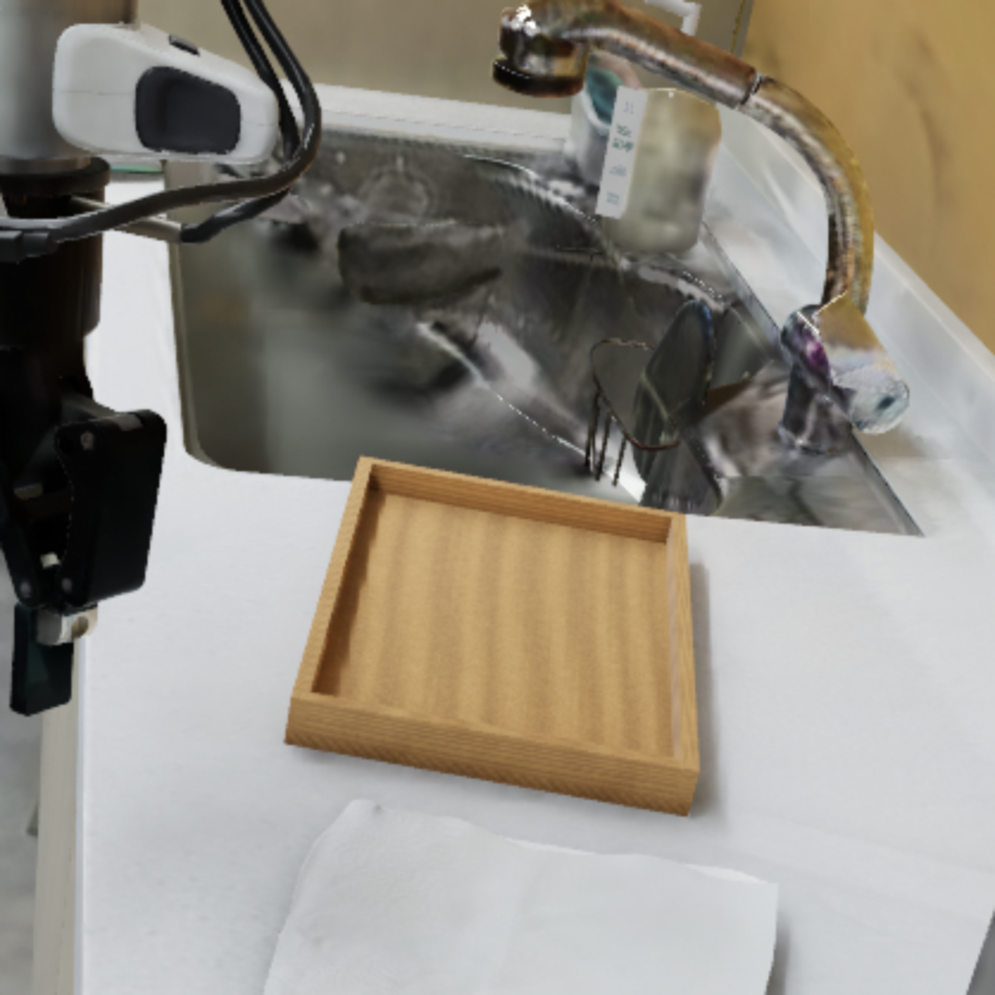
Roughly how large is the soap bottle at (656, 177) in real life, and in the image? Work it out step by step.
Real size ≈ 13.2 cm
Opposite edges: (644, 249), (673, 88)
Apparent size = √((673 - 644)² + (249 - 88)²) = 164 px
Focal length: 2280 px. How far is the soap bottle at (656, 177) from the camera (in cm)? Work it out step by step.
Depth = focal length × real size / apparent size = 2280 × 13.2 / 164 = 183.5 cm
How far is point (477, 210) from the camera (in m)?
2.12
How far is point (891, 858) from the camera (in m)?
1.05
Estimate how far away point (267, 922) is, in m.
0.93
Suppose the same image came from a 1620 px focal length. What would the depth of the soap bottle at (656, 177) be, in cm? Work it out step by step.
Depth = focal length × real size / apparent size = 1620 × 13.2 / 164 = 130.4 cm
